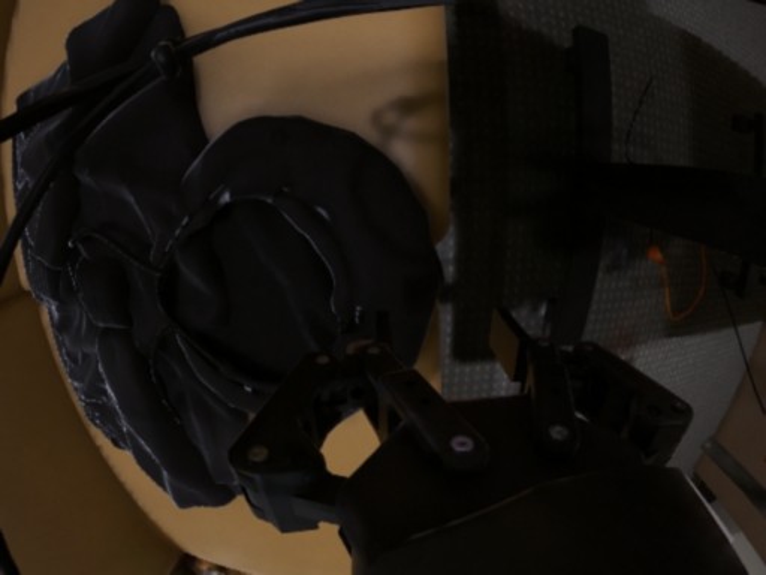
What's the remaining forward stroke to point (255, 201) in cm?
around 3.6 cm
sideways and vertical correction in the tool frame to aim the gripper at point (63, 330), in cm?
36.3 cm to the left, 4.4 cm down
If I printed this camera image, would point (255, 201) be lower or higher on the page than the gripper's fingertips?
higher
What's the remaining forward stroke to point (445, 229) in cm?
around 7.3 cm
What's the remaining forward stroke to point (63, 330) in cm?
around 5.5 cm
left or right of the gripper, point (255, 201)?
left
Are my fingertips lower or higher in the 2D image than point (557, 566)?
higher
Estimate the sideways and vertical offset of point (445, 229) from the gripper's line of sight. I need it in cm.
1.4 cm to the right, 3.8 cm up
